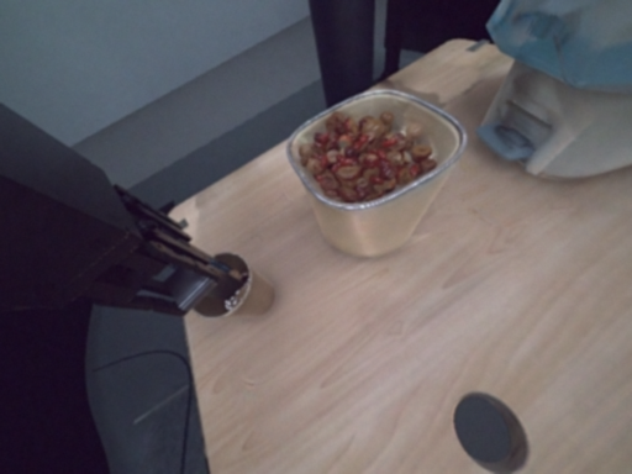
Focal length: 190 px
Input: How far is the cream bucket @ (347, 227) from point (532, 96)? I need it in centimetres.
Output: The distance of the cream bucket @ (347, 227) from point (532, 96) is about 27.9 cm.
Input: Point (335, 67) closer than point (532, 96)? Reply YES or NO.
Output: NO
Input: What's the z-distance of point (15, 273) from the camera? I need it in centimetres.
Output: Relative to the camera, point (15, 273) sits at a depth of 6.3 cm.
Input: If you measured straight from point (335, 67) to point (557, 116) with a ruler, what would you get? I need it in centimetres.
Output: In the real scene, point (335, 67) and point (557, 116) are separated by 49.0 cm, point to point.
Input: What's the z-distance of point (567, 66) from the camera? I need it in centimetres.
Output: Point (567, 66) sits 17.6 cm from the camera.
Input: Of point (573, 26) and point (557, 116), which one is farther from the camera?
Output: In this photo, of point (557, 116) and point (573, 26), the more distant one is point (557, 116).
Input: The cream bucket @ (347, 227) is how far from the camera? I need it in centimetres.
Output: The distance from the camera to the cream bucket @ (347, 227) comes out to 18.3 cm.
